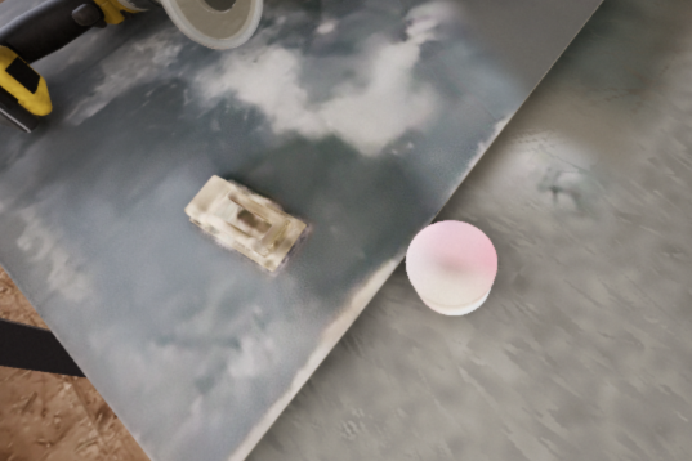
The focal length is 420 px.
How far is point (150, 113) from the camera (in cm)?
35.1
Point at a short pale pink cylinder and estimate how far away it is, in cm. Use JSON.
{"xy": [450, 282], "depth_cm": 23.8}
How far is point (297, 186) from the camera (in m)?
0.293
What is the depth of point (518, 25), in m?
0.335
